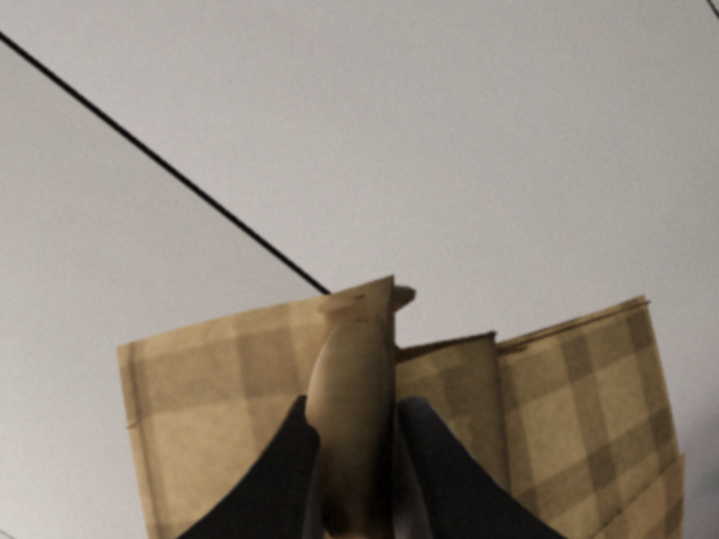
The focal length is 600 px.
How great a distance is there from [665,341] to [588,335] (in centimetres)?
42.4

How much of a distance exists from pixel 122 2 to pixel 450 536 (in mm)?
436

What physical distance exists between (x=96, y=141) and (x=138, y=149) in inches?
1.35

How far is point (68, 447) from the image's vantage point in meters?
0.490

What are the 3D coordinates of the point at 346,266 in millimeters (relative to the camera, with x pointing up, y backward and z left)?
(3, -495, 11)

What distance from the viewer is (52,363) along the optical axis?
1.532 feet

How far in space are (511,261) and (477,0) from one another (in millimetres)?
218

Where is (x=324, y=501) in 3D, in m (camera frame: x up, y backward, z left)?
(-0.041, -0.101, 0.006)

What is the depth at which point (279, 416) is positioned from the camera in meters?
0.124

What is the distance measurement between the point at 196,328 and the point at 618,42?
426 millimetres

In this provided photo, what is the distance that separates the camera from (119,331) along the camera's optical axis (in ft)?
1.553

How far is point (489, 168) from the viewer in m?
0.466

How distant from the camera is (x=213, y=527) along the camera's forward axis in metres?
0.071

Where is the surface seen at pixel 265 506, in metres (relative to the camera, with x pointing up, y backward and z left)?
(-0.033, -0.077, 0.013)

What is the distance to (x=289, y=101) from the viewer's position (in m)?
0.433

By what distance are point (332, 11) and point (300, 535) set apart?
1.317ft

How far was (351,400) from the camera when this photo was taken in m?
0.102

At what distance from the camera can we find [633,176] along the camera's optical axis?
475 millimetres
